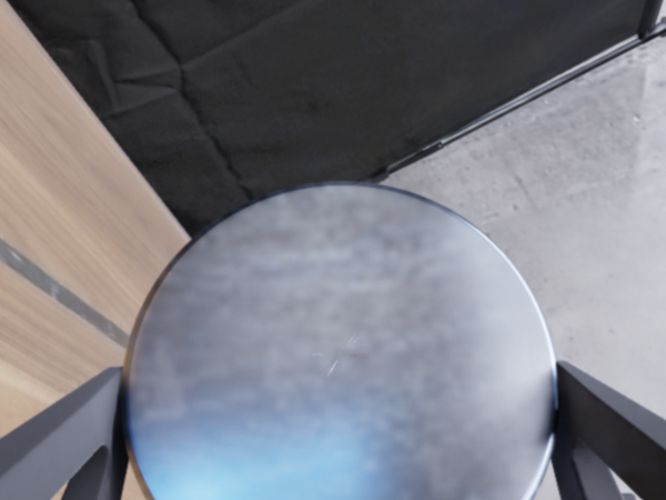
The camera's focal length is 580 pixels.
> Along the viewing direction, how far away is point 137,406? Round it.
10 cm.
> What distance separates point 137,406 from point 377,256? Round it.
5 cm.
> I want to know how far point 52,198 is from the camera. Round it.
45 cm.
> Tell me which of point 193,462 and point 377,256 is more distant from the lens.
Point 377,256.
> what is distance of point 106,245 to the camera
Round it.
52 cm.
